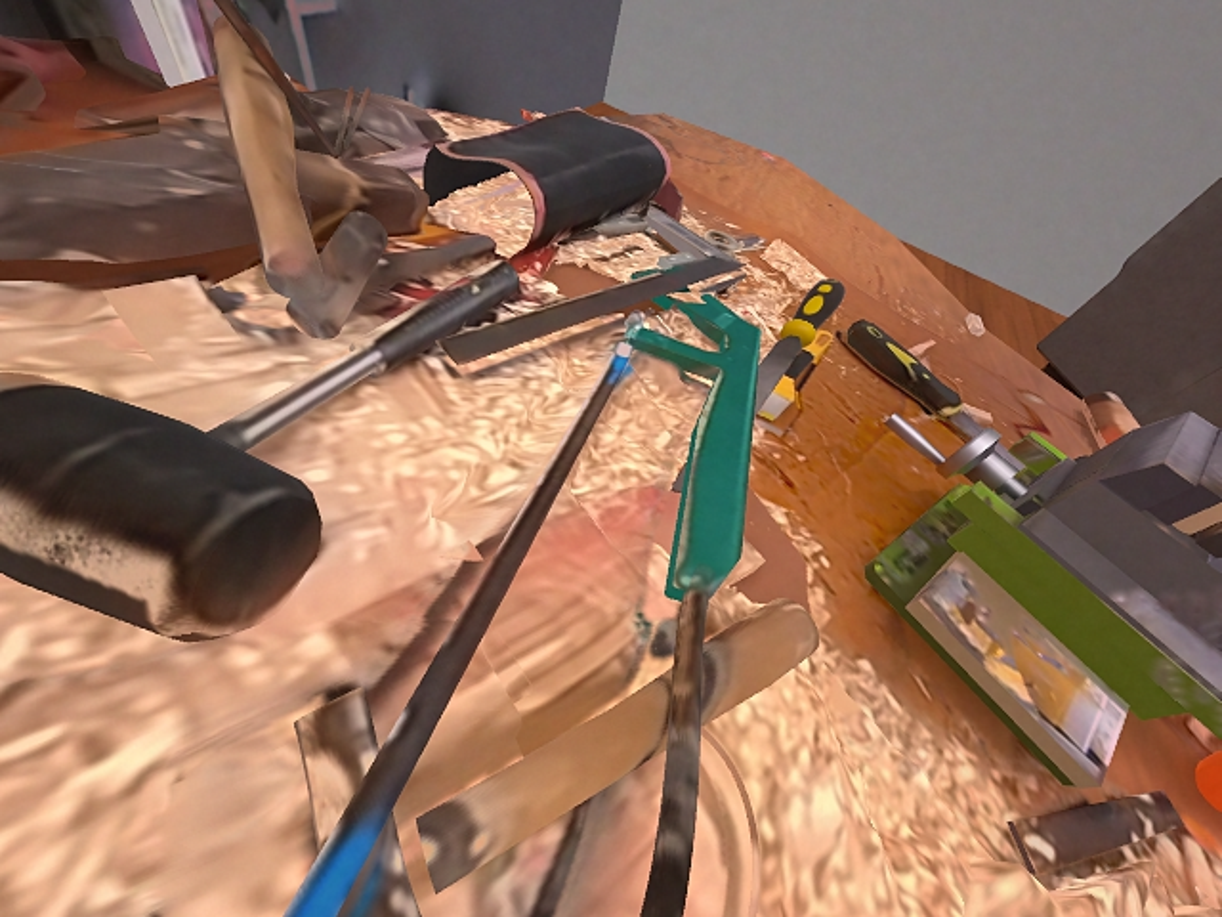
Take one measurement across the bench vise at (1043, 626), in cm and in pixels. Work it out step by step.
Physical span ~ 17.1 cm
Endpoints: (1043, 439), (1043, 766)
Span in the image = 766 - 439 = 327 px
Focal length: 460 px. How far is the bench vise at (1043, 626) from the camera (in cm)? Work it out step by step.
Depth = focal length * physical span / span in the image = 460 * 17.1 / 327 = 24.1 cm
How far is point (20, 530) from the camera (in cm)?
12.9
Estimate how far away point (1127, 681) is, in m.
0.21
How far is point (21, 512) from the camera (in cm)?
12.8
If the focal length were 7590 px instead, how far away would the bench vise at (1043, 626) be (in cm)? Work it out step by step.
Depth = focal length * physical span / span in the image = 7590 * 17.1 / 327 = 396.9 cm
